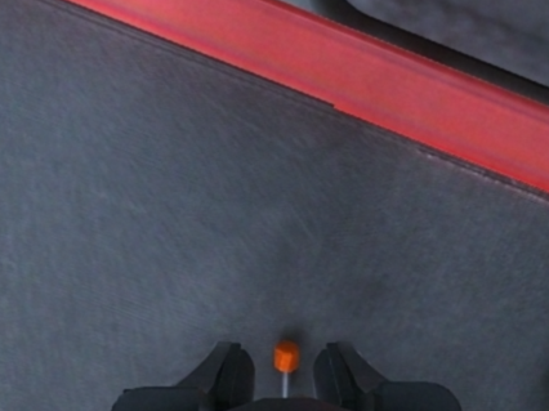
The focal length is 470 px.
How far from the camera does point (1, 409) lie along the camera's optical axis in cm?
24.2

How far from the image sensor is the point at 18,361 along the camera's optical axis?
23.5cm

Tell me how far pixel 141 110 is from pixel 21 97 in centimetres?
5.3

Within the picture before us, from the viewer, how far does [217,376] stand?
0.17 m

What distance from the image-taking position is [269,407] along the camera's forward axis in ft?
0.37

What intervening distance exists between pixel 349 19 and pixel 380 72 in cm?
58.3

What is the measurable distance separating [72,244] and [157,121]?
7.1 centimetres

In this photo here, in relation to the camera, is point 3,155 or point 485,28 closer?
point 3,155

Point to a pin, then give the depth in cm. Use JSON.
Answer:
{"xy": [288, 365], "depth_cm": 21.8}

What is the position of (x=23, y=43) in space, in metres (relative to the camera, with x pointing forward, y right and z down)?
(0.199, -0.109, -0.071)

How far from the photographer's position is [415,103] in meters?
0.20

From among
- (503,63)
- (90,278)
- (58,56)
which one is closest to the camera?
(58,56)

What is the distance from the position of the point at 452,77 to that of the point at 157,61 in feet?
0.42

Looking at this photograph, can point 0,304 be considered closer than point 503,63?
Yes

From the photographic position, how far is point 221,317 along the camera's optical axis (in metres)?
0.23

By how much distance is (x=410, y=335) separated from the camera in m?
0.23

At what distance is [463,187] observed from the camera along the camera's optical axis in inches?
8.20

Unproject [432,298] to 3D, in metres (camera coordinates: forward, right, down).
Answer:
(0.220, 0.073, 0.042)
